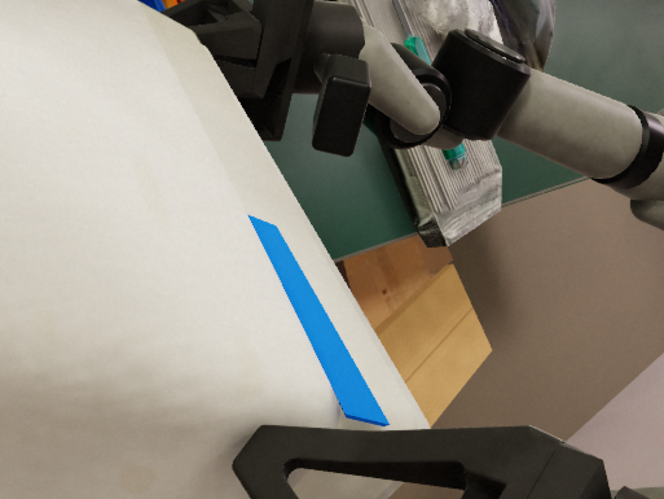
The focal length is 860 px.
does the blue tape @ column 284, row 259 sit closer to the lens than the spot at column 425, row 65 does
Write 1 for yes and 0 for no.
1
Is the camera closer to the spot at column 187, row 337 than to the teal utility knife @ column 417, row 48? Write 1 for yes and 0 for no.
1
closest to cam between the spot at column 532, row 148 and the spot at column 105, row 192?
spot at column 105, row 192
